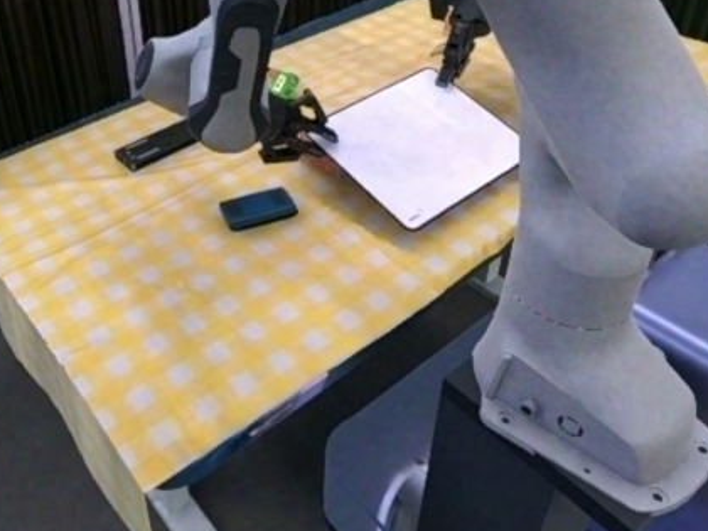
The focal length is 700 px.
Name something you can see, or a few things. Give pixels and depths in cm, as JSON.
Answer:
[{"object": "blue eraser", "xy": [250, 218], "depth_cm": 103.8}, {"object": "whiteboard", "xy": [454, 155], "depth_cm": 114.3}]

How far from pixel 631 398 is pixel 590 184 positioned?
26.0 cm

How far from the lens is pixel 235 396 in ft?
2.776

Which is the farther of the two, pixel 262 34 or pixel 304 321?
pixel 304 321

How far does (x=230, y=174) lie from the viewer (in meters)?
1.146

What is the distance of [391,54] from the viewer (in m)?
1.486

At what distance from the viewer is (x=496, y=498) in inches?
36.90

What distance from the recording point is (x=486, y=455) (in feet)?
2.990

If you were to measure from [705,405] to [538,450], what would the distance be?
0.805ft

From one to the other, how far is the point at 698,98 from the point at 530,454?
406 mm

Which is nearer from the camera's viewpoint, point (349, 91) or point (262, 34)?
point (262, 34)

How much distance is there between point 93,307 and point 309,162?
45.0cm

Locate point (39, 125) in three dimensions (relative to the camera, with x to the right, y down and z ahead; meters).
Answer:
(-0.772, -0.334, 1.579)

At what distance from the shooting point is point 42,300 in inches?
35.95

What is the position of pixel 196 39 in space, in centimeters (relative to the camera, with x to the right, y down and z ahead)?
(-18.9, -27.5, 80.9)

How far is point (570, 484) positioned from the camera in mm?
805

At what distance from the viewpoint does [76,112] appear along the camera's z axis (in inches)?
64.36

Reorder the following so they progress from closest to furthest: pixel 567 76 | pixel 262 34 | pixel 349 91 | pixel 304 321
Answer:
pixel 567 76 → pixel 262 34 → pixel 304 321 → pixel 349 91
